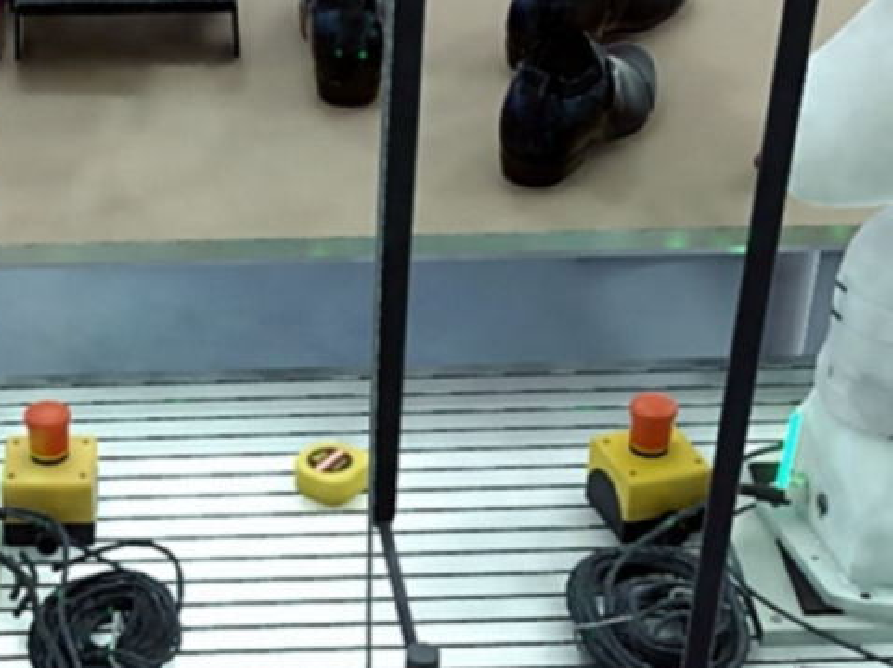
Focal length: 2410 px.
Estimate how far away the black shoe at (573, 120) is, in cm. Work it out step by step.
Actual span ≈ 13.6 cm
Edges: (556, 185), (595, 42)
Span in pixels = √((595 - 556)² + (185 - 42)²) = 148 px
Distance = focal length · actual span / span in pixels = 2410 · 13.6 / 148 = 221.5 cm
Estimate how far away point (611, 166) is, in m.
2.168
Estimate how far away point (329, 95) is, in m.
2.259
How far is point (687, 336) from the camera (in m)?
3.660
